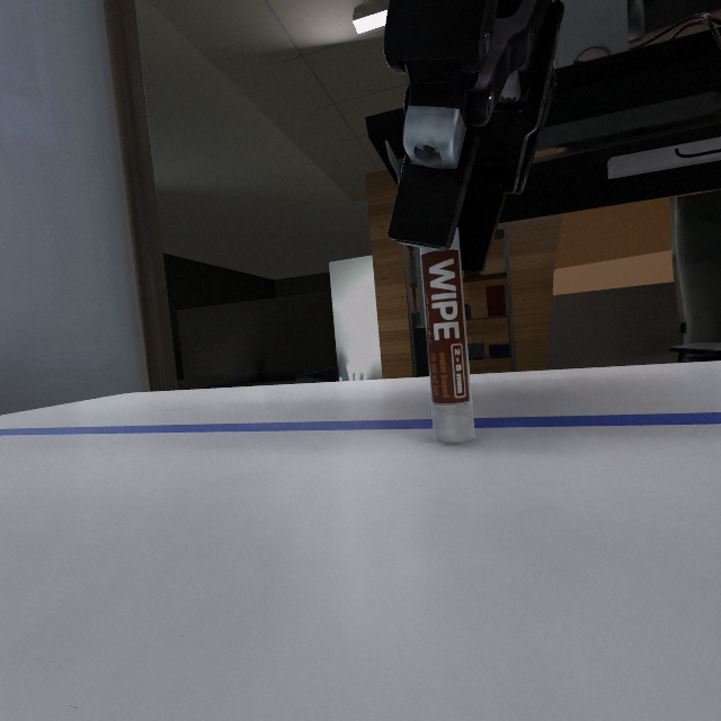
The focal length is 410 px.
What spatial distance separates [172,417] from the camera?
32.0 cm

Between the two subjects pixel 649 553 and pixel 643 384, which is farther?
pixel 643 384

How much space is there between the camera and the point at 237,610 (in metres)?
0.075

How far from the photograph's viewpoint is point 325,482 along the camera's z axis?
14.0 centimetres

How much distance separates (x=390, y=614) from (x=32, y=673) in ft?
0.187

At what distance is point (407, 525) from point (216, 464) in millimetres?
102

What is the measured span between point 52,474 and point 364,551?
163 millimetres

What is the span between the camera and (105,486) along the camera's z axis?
15.7 centimetres

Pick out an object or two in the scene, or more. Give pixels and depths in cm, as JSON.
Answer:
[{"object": "brown marker", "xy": [451, 355], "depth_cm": 17.1}]

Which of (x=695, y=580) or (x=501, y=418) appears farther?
(x=501, y=418)

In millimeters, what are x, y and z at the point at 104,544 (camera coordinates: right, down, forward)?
(-67, 48, 107)

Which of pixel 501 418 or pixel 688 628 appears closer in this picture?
pixel 688 628

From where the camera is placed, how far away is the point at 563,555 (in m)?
0.083

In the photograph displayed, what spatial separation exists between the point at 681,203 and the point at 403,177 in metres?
1.459

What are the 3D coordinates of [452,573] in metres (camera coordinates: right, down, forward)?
(0.018, 0.042, 0.080)

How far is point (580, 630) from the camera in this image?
6.3 centimetres

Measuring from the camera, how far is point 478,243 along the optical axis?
193 mm

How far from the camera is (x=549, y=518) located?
0.328 ft
